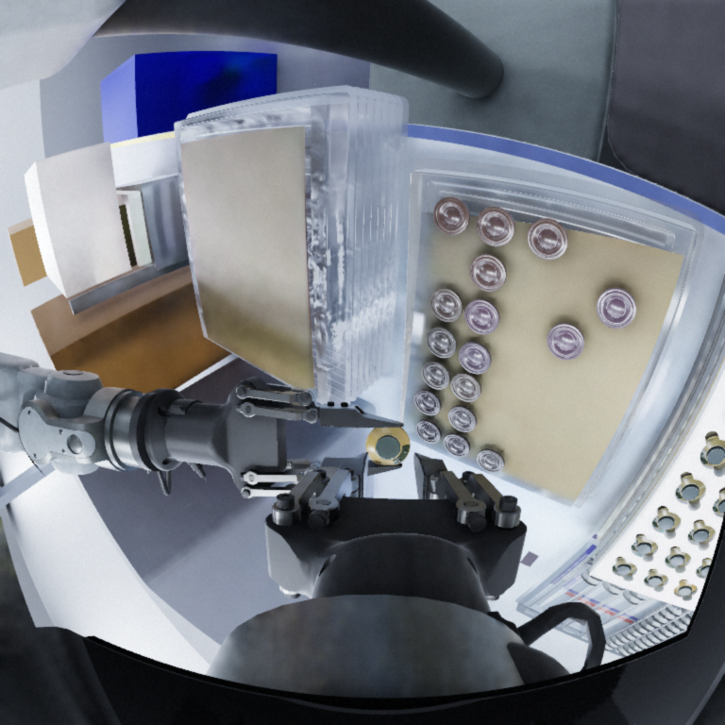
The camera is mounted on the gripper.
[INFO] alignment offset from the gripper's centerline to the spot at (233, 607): 21.8 cm left, 31.1 cm down
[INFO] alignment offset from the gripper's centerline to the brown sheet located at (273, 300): 12.1 cm left, 11.7 cm up
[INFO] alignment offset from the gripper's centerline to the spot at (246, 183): 13.7 cm left, 23.0 cm up
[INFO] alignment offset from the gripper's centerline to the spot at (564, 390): 16.1 cm right, 3.1 cm up
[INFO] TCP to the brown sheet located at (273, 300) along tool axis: 14.5 cm
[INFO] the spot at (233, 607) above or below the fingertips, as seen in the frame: below
